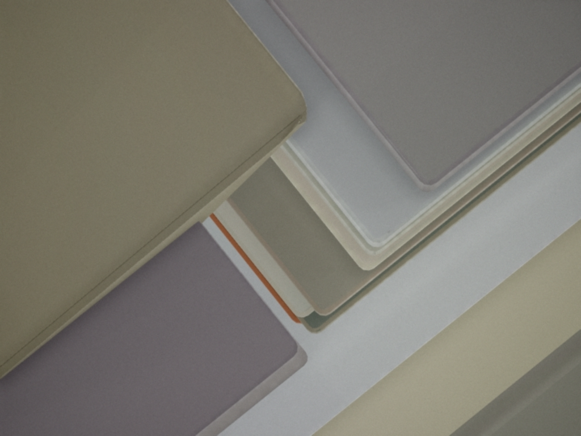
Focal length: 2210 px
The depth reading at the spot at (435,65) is 56 cm.
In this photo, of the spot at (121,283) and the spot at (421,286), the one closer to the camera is the spot at (121,283).
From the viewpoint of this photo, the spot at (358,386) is 70 cm away.
